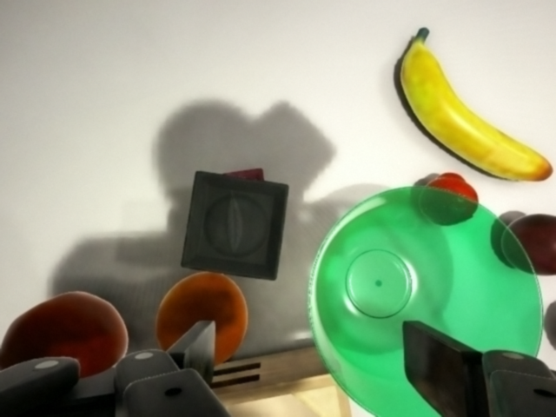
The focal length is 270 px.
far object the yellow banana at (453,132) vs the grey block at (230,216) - The yellow banana.
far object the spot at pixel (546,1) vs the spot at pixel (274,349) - The spot at pixel (546,1).
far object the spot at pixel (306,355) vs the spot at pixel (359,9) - The spot at pixel (359,9).
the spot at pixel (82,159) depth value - 26.7 cm.
